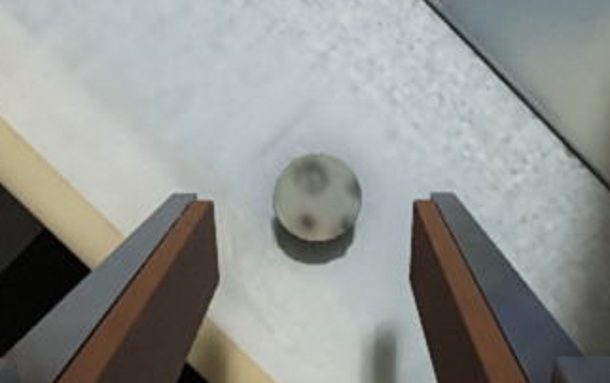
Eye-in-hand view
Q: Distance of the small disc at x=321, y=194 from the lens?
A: Depth: 11.3 centimeters.
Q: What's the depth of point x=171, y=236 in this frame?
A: I'd estimate 6.9 centimeters.
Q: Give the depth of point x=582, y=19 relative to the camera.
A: Point x=582, y=19 sits about 11.5 centimeters away.
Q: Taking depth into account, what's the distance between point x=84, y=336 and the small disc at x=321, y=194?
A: Somewhere around 7.1 centimeters.
